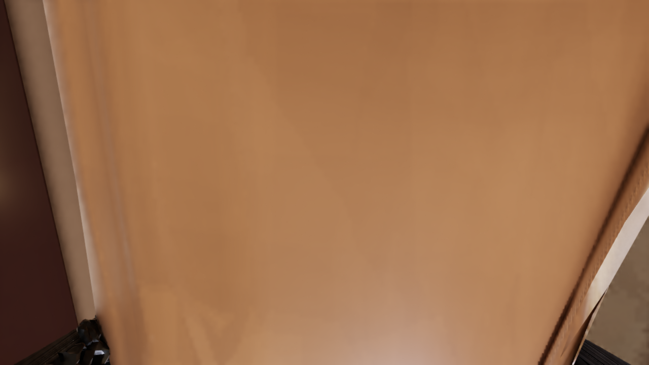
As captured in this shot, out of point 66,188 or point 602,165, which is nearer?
point 602,165

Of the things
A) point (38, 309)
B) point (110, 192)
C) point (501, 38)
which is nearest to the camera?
point (501, 38)

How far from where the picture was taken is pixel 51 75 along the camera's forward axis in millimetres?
136

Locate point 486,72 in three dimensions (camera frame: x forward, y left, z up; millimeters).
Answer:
(43, -17, 12)

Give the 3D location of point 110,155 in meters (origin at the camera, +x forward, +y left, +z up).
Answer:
(0.060, 0.031, 0.004)

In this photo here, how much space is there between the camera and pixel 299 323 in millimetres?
60

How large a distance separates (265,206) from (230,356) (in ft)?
0.096

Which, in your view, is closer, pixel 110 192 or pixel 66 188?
pixel 110 192

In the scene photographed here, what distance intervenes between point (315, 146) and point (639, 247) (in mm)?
314

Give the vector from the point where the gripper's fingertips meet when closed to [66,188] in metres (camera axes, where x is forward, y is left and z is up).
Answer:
(0.051, 0.092, 0.031)

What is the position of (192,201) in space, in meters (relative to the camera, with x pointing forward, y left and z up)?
(0.057, 0.018, -0.003)

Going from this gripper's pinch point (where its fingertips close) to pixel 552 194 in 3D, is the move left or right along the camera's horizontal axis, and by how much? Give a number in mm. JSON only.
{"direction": "right", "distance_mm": 30}

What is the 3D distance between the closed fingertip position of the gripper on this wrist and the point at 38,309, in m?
0.105

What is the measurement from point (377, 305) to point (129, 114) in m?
0.042

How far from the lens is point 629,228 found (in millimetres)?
53

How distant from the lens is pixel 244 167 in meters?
0.051

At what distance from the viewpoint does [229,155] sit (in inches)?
2.01

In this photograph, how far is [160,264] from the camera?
6.3 cm

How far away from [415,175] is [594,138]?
0.81 inches

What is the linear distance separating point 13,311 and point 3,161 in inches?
1.93

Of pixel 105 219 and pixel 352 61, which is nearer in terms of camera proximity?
pixel 352 61

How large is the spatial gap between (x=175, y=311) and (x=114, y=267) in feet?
0.049

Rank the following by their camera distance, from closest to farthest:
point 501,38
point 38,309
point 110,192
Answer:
1. point 501,38
2. point 110,192
3. point 38,309

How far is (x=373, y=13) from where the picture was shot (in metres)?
0.042

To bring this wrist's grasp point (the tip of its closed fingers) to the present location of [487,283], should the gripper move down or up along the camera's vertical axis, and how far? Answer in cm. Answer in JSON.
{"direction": "up", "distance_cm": 2.0}

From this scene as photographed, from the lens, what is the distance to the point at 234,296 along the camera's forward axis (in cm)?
6.1

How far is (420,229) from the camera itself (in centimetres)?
5.2
